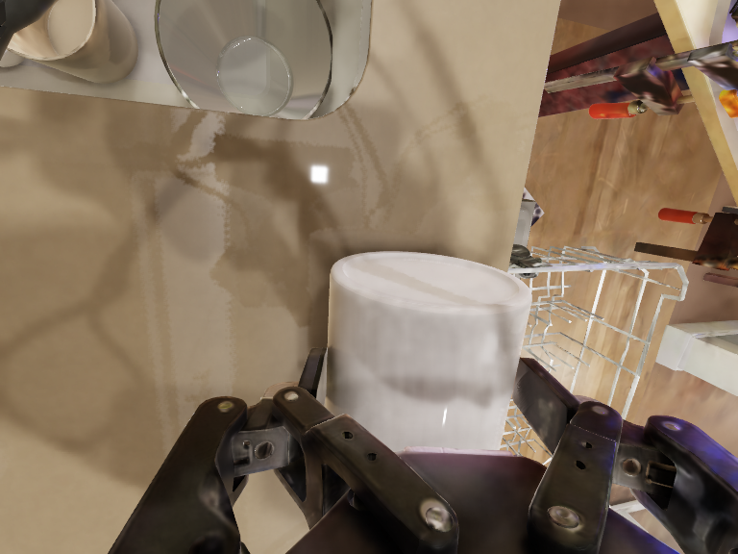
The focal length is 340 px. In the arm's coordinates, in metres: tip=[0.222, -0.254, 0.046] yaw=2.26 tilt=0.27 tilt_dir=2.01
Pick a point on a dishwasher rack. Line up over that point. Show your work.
Dishwasher rack: pixel (528, 265)
Spot straight below the gripper: (396, 334)
Offset right in the image ≈ 0.229 m
Offset up in the image ≈ -0.008 m, ignoring height (the point only appears above the landing spot because of the viewpoint)
Image right, in the arm's axes = (cos(yaw), sin(yaw)) = (cos(2.26), sin(2.26)) = (-0.636, 0.772)
Image up, in the arm's axes = (-sin(yaw), cos(yaw)) = (-0.772, -0.636)
Move = offset right × image right + offset up × image up = 0.229 × (-0.636, 0.772) + (-0.008) × (-0.772, -0.636) = (-0.139, 0.182) m
Target = tip + move = (0.222, -0.254) + (-0.139, 0.182) = (0.083, -0.072) m
Length of the move = √((-0.139)² + 0.182²) = 0.229 m
Already lined up (within 0.02 m)? 0.229 ≥ 0.02, so no
